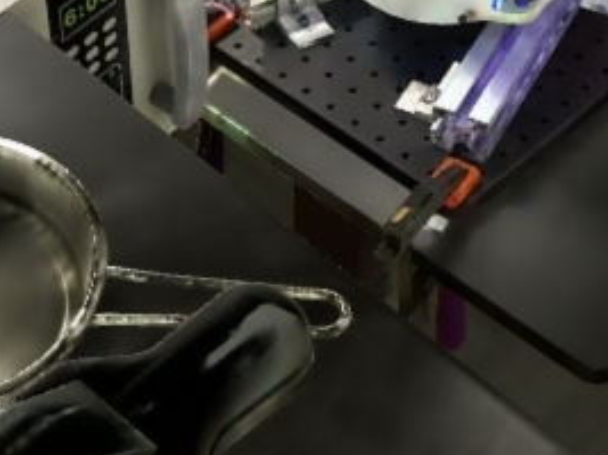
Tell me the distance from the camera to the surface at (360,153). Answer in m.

1.23 m

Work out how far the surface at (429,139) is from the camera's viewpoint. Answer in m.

1.23 m

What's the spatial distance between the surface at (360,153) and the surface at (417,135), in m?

0.04 m

